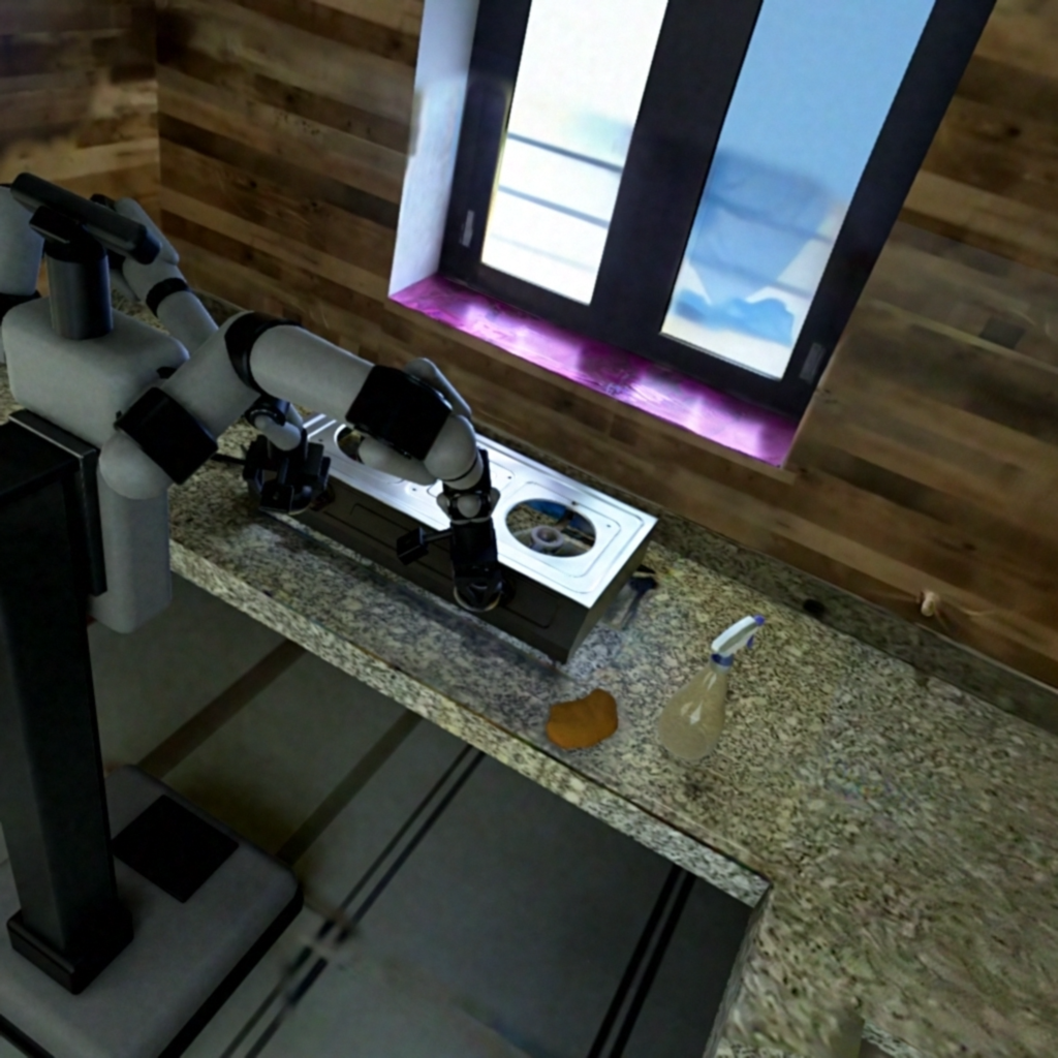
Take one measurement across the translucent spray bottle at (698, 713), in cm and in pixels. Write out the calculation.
True size ≈ 8.9 cm
Opposite edges: (668, 700), (724, 724)
Size in the image = √((724 - 668)² + (724 - 700)²) = 61 px
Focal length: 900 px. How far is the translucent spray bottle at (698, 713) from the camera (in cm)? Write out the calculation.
Distance = focal length · true size / size in the image = 900 · 8.9 / 61 = 131.3 cm
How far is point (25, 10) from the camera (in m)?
1.559
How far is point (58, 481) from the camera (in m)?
1.010
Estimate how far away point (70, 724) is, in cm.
122.4
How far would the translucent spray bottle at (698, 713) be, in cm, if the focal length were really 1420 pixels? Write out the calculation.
Distance = focal length · true size / size in the image = 1420 · 8.9 / 61 = 207.2 cm
